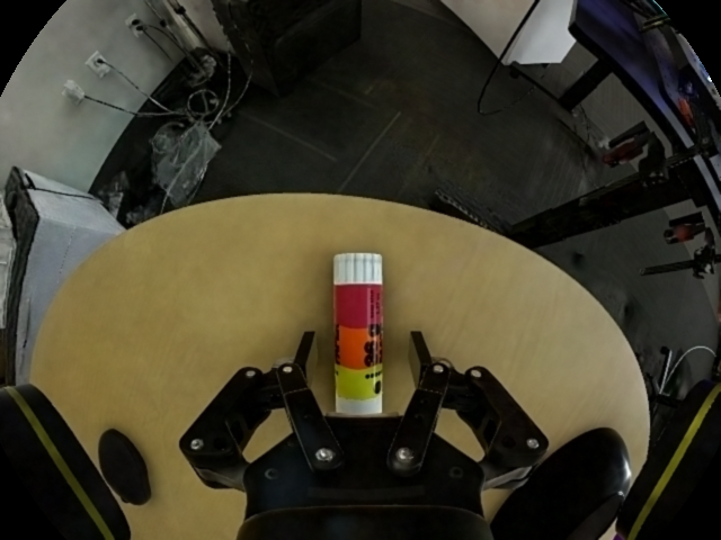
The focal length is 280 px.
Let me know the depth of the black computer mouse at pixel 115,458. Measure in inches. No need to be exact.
6

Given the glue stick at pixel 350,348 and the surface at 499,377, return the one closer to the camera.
glue stick at pixel 350,348

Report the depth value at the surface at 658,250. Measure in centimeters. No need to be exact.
94

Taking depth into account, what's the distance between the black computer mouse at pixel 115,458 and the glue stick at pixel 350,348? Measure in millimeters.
272

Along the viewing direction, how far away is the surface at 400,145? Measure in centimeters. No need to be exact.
95

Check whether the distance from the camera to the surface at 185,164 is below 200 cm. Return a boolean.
True

